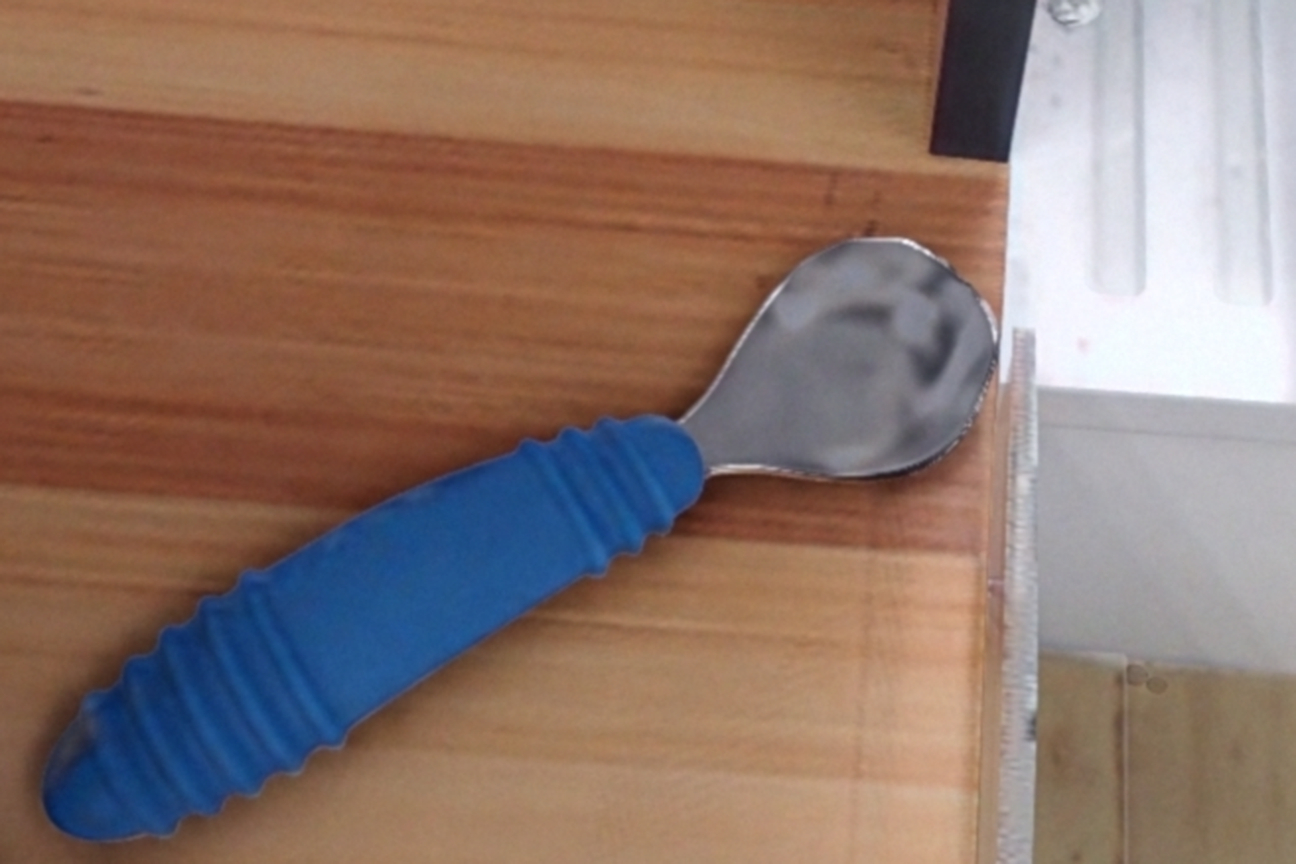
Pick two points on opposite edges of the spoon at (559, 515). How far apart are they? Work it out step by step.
Physical span ≈ 12.9 cm
Endpoints: (43, 774), (986, 302)
Apparent span = √((986 − 43)² + (774 − 302)²) = 1055 px
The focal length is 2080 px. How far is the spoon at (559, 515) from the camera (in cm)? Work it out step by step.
Distance from the camera = focal length × physical span ÷ apparent span = 2080 × 12.9 ÷ 1055 = 25.4 cm
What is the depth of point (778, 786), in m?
0.25
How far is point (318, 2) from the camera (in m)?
0.31
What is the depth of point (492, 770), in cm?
25.2
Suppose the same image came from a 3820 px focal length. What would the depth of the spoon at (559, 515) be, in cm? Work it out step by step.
Distance from the camera = focal length × physical span ÷ apparent span = 3820 × 12.9 ÷ 1055 = 46.7 cm
